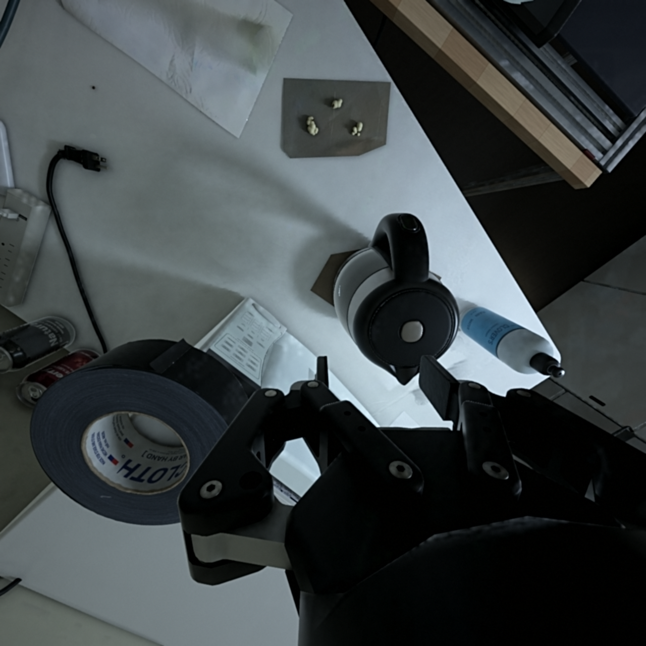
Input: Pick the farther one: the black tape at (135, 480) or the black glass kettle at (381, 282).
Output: It's the black glass kettle.
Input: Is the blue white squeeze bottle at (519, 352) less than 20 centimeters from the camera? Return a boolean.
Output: False
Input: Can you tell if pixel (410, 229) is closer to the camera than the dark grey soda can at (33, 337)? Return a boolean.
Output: True
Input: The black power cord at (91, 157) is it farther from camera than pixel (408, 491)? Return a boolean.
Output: True
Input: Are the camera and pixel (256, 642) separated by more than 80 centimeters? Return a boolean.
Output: False
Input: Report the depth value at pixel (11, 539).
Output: Looks like 30.6 centimeters.
